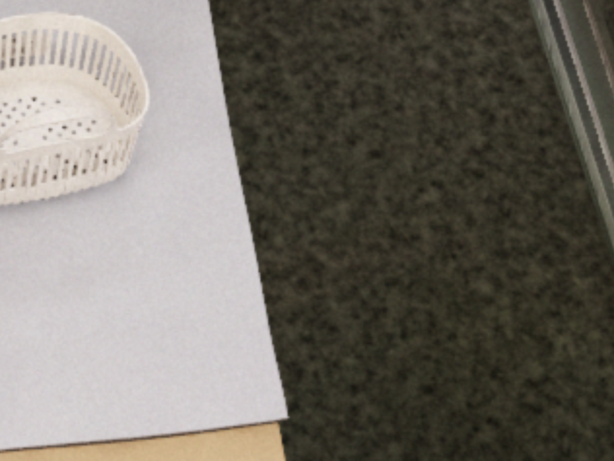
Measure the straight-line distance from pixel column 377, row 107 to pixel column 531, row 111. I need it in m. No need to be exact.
0.2 m
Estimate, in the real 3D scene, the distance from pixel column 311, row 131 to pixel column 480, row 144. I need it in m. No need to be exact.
0.2 m
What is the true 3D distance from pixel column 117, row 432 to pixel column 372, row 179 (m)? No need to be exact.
1.0 m
